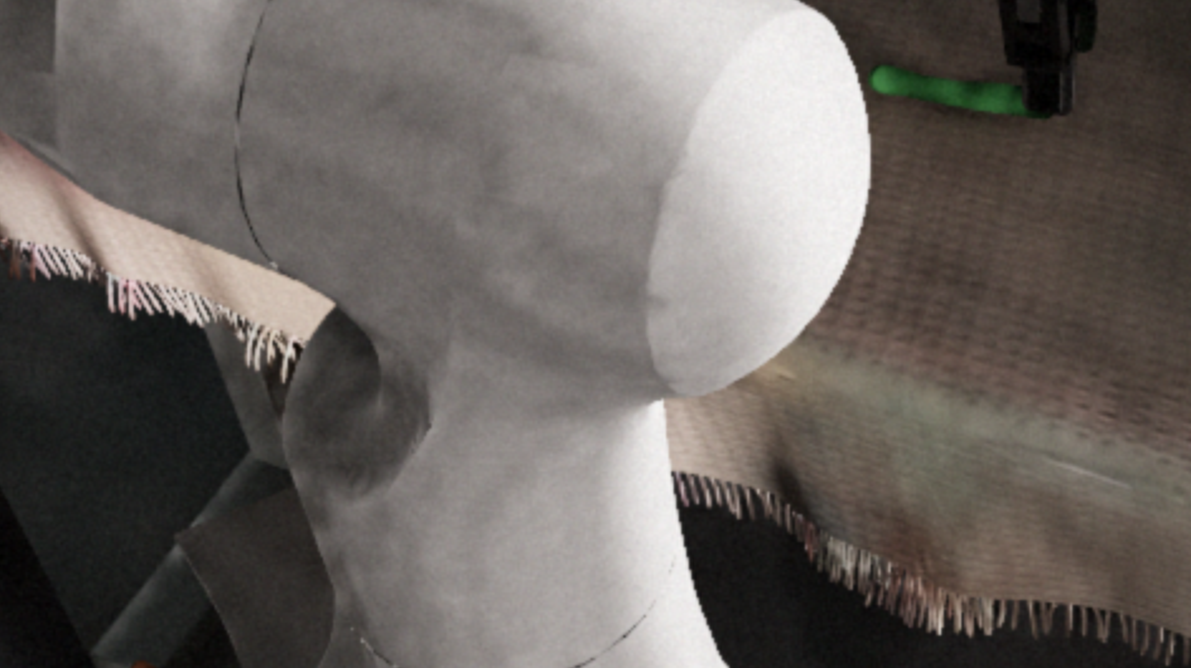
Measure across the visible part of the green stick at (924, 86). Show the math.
Physical size ≈ 6.2 cm
Edges: (868, 77), (998, 98)
Size in the image = √((998 - 868)² + (98 - 77)²) = 132 px
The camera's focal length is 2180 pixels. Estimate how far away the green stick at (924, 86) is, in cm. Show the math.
Distance = focal length · physical size / size in the image = 2180 · 6.2 / 132 = 102.4 cm
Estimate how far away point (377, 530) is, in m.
0.599
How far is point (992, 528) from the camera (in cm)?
92.8
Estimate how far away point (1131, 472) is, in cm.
87.0
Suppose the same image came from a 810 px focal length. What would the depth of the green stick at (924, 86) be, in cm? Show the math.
Distance = focal length · physical size / size in the image = 810 · 6.2 / 132 = 38.0 cm
